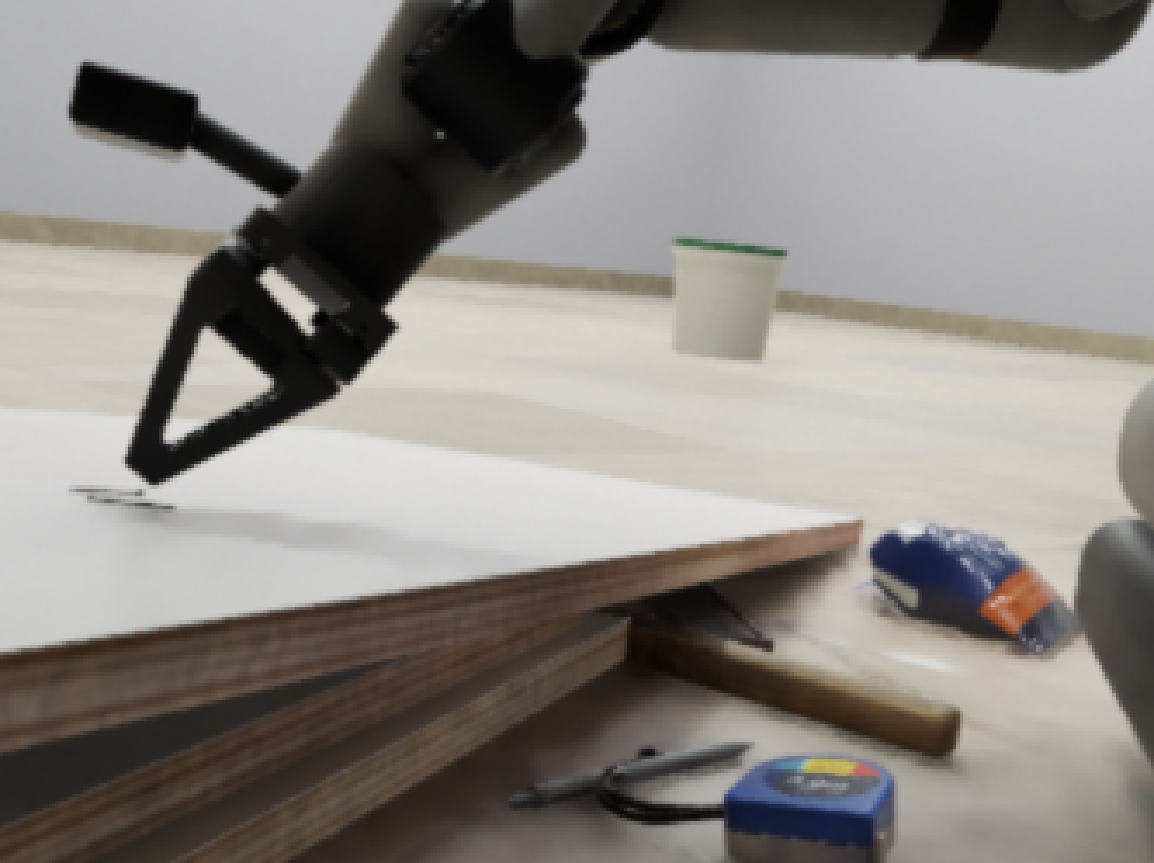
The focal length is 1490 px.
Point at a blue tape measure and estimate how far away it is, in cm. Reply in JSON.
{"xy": [819, 826], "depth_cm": 53.7}
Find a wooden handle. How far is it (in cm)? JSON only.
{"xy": [861, 708], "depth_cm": 72.5}
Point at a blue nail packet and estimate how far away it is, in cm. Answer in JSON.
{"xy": [958, 570], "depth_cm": 97.1}
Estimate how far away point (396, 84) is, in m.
0.555
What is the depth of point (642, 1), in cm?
57.1
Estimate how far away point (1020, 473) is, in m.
1.871
